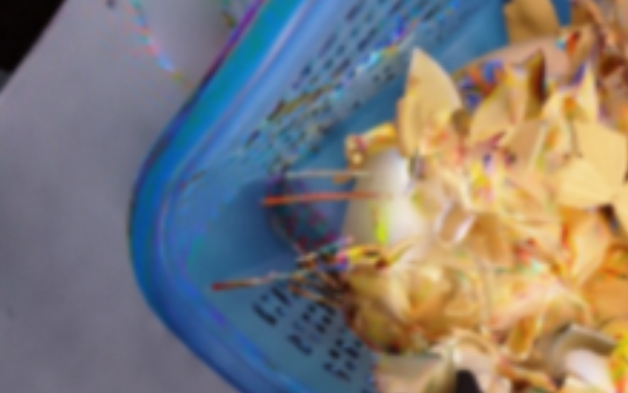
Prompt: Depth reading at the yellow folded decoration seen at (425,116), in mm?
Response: 148mm.

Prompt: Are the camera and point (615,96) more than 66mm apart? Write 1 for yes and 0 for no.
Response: 1

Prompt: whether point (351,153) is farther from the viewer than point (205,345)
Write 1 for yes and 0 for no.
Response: 1

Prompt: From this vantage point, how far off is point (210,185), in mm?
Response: 166mm.

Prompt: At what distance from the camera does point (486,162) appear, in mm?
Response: 141mm.

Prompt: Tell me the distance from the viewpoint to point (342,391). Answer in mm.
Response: 146mm.

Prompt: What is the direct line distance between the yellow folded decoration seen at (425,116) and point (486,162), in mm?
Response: 22mm.

